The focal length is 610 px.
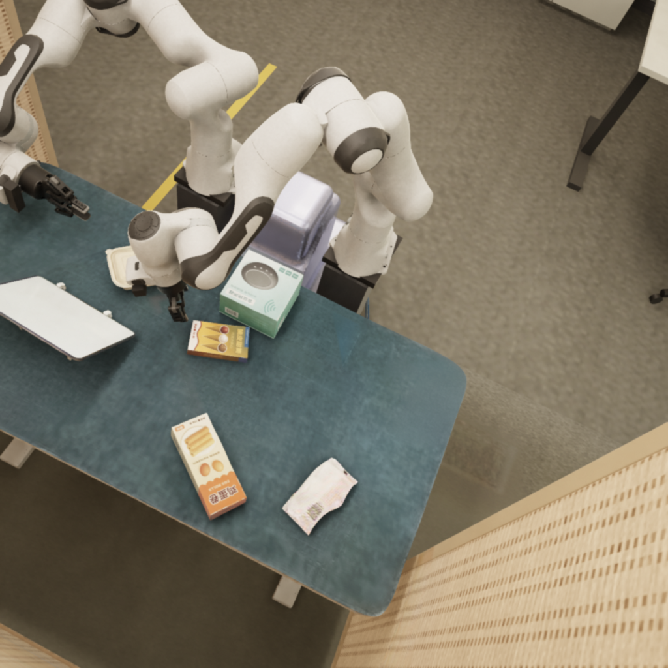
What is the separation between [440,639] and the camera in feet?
3.498

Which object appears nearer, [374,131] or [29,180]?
[374,131]

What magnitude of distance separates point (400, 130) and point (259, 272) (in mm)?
547

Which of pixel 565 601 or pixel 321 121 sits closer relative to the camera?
pixel 565 601

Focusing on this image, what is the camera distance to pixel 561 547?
31.17 inches

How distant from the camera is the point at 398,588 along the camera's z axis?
151.3 cm

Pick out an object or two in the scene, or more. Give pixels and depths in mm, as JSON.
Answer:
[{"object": "speaker box", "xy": [253, 297], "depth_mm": 1544}, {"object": "white board", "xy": [45, 313], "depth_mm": 1398}, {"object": "egg roll box", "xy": [198, 438], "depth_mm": 1384}]

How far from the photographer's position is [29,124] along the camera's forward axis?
1.501m

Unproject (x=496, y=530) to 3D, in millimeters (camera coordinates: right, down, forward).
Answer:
(279, 339, 1048)

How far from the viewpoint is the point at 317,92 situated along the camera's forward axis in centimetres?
114.3

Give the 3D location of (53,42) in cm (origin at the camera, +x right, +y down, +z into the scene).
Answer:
(-67.5, -70.2, 146.2)

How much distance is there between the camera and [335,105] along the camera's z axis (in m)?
1.129

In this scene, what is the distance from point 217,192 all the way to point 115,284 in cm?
42.7

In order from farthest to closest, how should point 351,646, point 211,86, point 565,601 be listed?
point 351,646 → point 211,86 → point 565,601

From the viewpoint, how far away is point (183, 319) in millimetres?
1446

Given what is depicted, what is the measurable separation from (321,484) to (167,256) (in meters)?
0.617

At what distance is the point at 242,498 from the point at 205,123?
3.031ft

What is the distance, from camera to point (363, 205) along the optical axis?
1539mm
